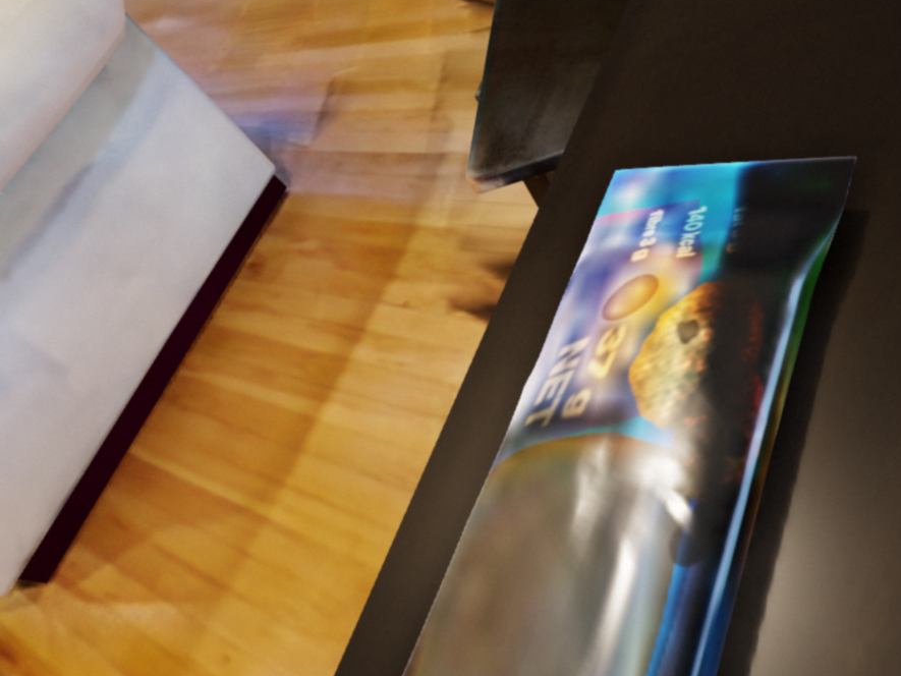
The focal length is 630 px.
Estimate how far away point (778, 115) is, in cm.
13.6
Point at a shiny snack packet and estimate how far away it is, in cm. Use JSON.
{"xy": [656, 381], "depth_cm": 9.7}
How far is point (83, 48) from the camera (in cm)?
107.8
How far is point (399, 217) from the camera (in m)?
1.353
